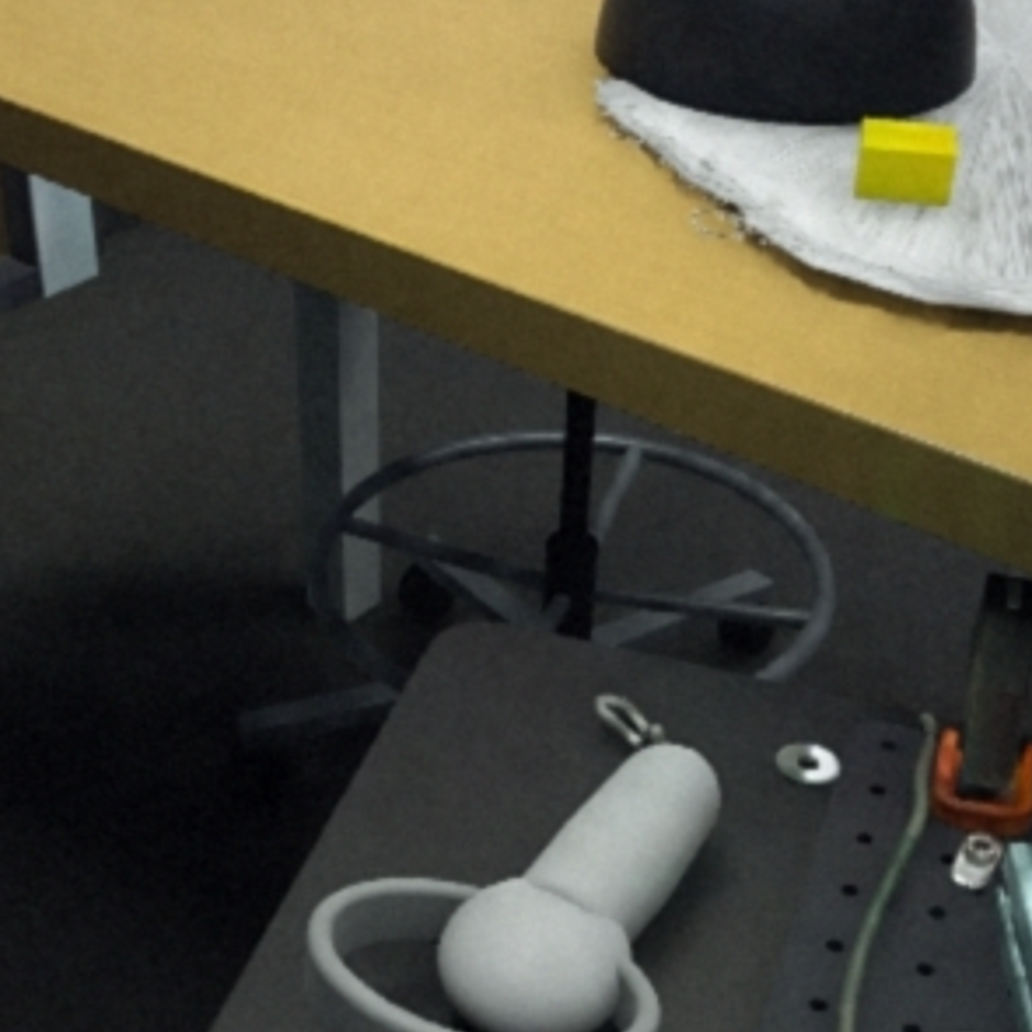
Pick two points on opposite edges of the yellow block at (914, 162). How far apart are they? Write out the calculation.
Actual size ≈ 3.6 cm
Endpoints: (857, 157), (954, 167)
Apparent size = √((954 − 857)² + (167 − 157)²) = 98 px
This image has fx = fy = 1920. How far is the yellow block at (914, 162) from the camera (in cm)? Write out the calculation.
Depth = focal length × actual size ÷ apparent size = 1920 × 3.6 ÷ 98 = 70.5 cm
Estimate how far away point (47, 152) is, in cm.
79.2
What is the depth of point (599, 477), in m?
2.509
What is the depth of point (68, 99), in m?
0.791
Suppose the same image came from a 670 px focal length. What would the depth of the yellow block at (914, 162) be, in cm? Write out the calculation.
Depth = focal length × actual size ÷ apparent size = 670 × 3.6 ÷ 98 = 24.6 cm
